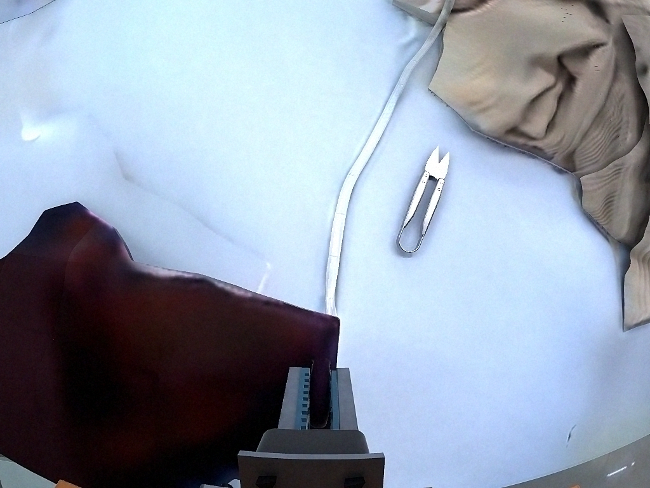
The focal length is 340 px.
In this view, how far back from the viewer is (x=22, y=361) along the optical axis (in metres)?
0.191

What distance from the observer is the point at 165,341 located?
0.201 meters

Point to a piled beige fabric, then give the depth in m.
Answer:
(574, 62), 0.245 m

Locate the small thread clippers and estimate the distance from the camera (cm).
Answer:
[435,169], 29.3 cm

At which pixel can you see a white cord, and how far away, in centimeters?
(343, 199), 29.0 centimeters

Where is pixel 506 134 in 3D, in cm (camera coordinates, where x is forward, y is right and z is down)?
(29.0, 18.0, -10.8)

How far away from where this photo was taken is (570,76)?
25.2cm

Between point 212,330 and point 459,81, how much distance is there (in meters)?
0.308

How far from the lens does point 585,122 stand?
254 mm

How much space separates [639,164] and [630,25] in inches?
5.80

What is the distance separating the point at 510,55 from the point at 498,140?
8.9 cm

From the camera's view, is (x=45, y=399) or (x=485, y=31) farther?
(x=485, y=31)

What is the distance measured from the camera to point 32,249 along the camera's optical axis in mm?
251

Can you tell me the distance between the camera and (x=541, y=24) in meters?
0.240

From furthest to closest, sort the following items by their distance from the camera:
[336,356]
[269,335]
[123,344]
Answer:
[123,344], [269,335], [336,356]

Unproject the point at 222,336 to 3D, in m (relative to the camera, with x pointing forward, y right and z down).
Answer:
(0.190, -0.061, 0.055)

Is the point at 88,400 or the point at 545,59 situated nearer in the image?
the point at 88,400

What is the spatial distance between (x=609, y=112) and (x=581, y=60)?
60 mm

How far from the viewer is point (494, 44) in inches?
10.53

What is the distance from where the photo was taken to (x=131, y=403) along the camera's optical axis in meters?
0.188
